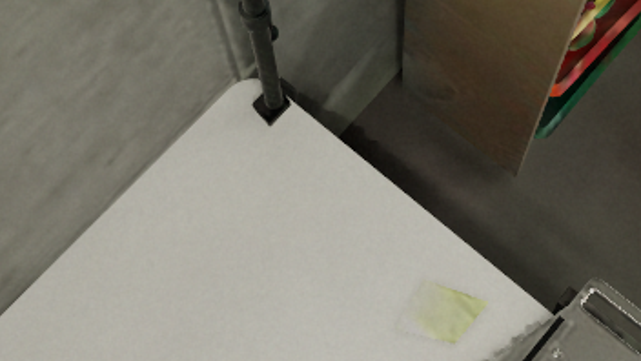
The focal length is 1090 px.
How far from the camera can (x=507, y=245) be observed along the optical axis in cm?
211.6

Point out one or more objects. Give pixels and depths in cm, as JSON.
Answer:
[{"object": "sticky note", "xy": [439, 323], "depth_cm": 141.4}, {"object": "grey mounting plate", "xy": [574, 360], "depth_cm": 137.1}]

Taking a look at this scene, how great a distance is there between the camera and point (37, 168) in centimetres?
126.5

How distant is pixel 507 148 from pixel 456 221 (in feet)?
0.59

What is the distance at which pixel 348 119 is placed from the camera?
7.174ft

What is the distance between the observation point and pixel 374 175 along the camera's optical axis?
1.49 metres

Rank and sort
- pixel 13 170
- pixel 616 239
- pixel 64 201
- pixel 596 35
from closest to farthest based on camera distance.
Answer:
pixel 13 170, pixel 64 201, pixel 596 35, pixel 616 239

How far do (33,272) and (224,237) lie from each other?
0.26 m

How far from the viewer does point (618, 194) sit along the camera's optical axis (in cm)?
213.6

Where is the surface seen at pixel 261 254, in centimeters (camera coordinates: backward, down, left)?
(-146.0, 9.9, 7.9)

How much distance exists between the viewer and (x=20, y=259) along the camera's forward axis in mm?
1393

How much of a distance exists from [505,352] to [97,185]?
0.57m

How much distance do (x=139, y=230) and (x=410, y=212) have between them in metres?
0.37

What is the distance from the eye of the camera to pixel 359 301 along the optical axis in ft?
4.70

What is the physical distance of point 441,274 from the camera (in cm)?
143.7

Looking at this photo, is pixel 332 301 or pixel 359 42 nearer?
pixel 332 301

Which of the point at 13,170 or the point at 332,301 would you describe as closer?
the point at 13,170

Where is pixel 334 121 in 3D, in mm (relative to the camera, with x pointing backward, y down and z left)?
(-2116, -115, -27)
